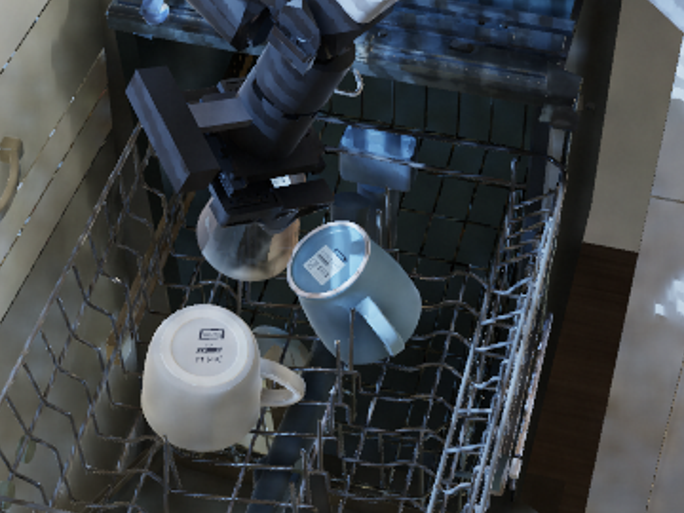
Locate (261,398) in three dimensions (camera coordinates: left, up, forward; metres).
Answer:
(0.067, -0.117, 1.345)

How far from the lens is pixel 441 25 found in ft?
4.257

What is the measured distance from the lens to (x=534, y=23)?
1.293m

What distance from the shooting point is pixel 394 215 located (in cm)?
146.0

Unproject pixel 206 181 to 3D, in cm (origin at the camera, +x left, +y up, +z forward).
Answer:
(9.4, 5.2, 112.3)

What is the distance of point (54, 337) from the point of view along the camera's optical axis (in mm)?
1542

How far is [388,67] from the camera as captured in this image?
127.3 cm

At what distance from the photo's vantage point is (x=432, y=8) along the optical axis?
1308 mm

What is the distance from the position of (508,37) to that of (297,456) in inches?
15.10

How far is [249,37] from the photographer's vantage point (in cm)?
113.4

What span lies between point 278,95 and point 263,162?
66 millimetres

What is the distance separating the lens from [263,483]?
133.3 cm
